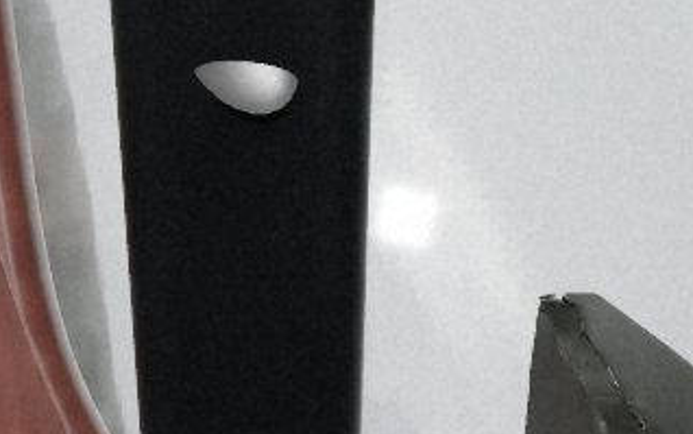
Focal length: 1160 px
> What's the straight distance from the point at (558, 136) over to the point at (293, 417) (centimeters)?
Roughly 14 cm in a straight line.
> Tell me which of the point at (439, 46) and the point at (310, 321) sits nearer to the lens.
That would be the point at (310, 321).
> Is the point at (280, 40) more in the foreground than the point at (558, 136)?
Yes
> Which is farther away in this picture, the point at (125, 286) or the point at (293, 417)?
It's the point at (125, 286).
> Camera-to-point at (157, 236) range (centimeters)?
I'd say 12 cm.
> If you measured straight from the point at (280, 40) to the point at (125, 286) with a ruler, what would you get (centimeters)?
roughly 14 cm
